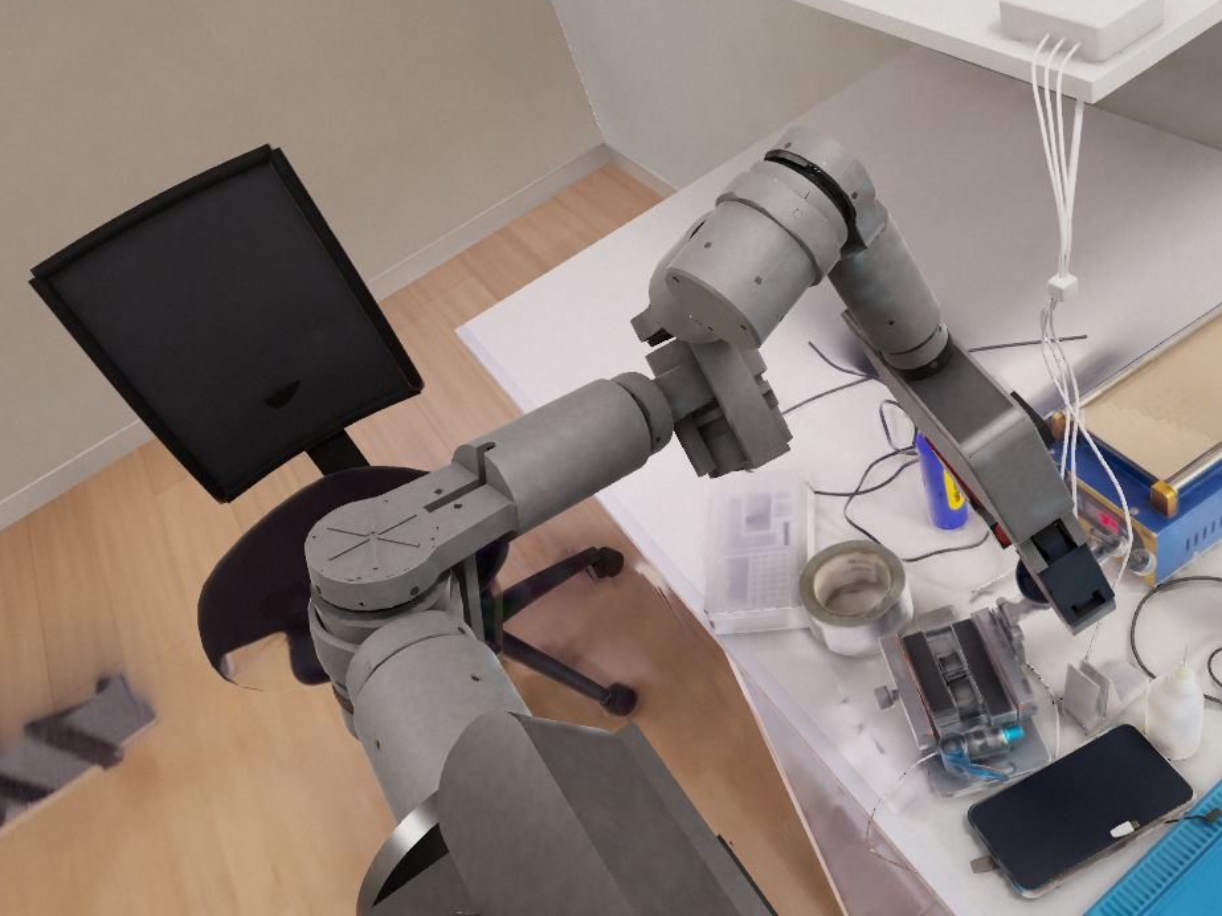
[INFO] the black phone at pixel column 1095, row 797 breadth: 9cm
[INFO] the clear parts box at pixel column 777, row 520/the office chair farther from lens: the office chair
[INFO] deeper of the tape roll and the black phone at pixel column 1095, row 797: the tape roll
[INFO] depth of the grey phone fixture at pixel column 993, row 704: 91cm
